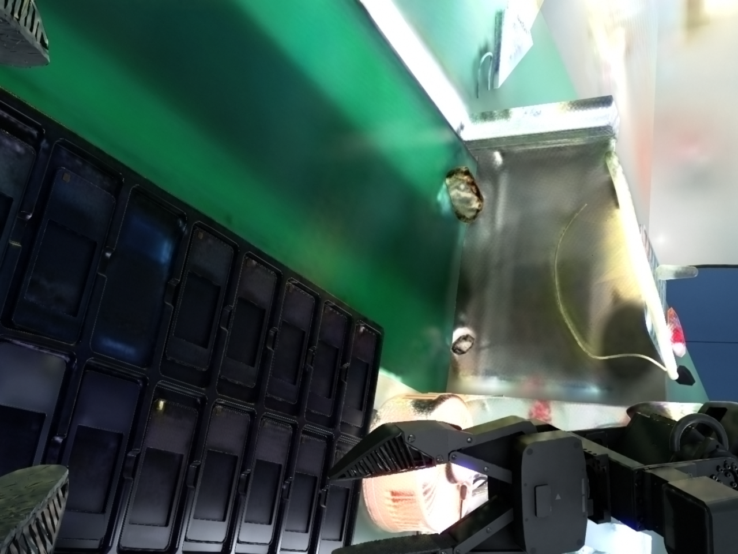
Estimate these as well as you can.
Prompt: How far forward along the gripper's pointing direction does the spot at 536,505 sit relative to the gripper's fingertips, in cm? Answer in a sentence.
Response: To be level with the spot at 536,505, the gripper must still advance 30.4cm.

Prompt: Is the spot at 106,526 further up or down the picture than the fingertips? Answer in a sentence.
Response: In the picture, the spot at 106,526 appears further down.

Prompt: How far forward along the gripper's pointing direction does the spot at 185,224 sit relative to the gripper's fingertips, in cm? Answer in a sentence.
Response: To be level with the spot at 185,224, the gripper must still advance 38.2cm.

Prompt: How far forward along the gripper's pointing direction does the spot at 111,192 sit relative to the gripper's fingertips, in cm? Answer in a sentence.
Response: To be level with the spot at 111,192, the gripper must still advance 32.4cm.

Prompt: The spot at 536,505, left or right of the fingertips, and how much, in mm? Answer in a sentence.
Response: With respect to the gripper tips, the lateral displacement of the spot at 536,505 is 162mm right.

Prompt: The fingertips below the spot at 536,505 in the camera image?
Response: No.

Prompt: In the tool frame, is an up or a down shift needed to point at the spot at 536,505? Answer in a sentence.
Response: In the gripper's own frame, the vertical direction toward the spot at 536,505 is down.

